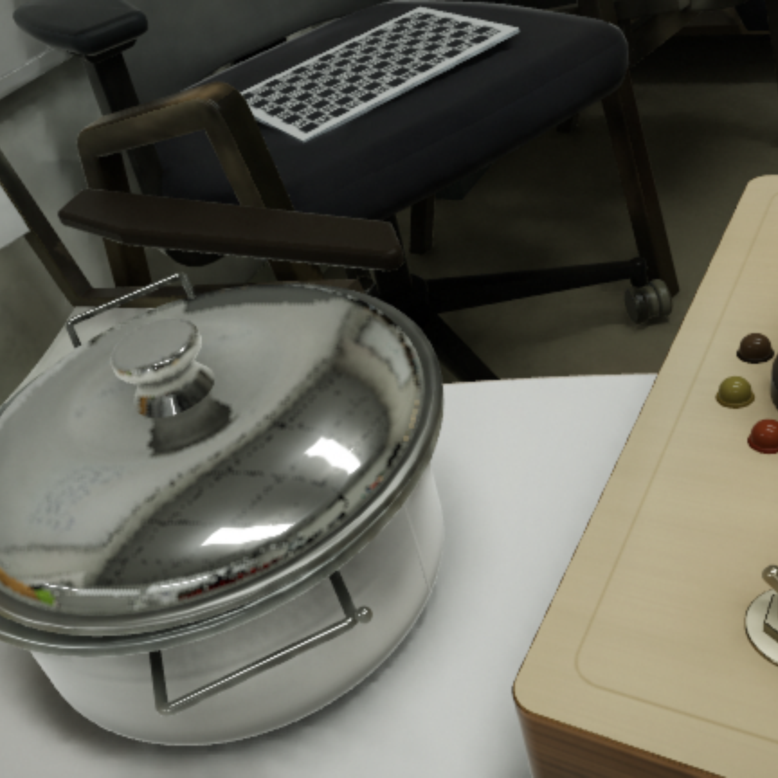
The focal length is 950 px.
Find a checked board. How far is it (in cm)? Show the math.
Pixel: (400, 40)
Endpoints: (262, 122), (477, 19)
Span in pixels = √((477 - 262)² + (122 - 19)²) = 238 px
Real span ≈ 29.5 cm
Distance from the camera = focal length × real span / span in pixels = 950 × 29.5 / 238 = 117.8 cm
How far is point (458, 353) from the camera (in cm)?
126.2
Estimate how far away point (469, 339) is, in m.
1.523
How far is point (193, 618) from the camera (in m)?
0.138
